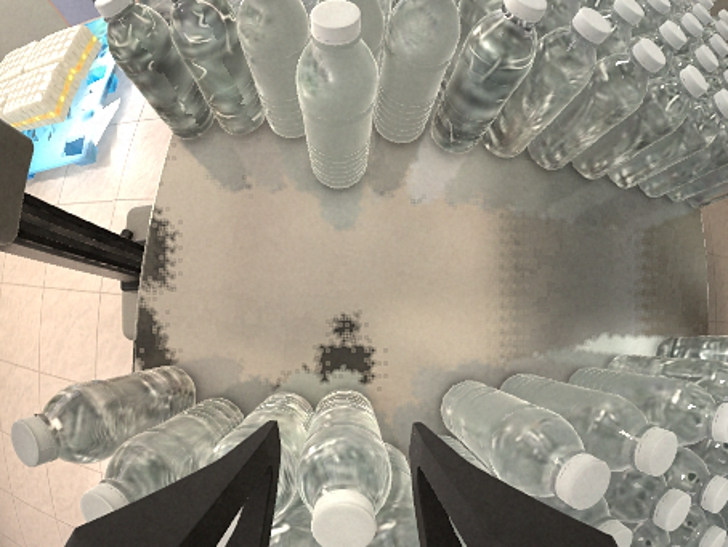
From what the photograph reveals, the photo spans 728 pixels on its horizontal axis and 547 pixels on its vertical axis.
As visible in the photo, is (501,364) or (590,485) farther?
(501,364)

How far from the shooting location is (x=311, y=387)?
0.335m

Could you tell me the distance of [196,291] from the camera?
34.2 centimetres

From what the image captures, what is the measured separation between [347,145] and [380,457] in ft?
0.734

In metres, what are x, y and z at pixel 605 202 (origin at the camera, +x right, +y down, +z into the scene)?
(0.313, -0.094, 0.384)

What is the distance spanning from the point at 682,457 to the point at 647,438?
0.384 ft

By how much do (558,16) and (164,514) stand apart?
0.380m

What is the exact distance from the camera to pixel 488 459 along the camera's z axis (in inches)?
8.13

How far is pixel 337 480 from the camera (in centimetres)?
15.0

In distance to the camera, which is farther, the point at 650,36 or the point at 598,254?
the point at 598,254

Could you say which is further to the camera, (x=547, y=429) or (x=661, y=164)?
(x=661, y=164)

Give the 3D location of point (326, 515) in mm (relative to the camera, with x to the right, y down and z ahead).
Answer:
(-16, 101, 125)

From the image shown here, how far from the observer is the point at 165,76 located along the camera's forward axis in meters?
0.253

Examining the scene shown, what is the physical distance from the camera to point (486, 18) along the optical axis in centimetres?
20.8

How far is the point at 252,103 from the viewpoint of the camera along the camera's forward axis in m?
0.323

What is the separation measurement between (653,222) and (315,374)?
493 mm

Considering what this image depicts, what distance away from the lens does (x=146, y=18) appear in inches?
7.73
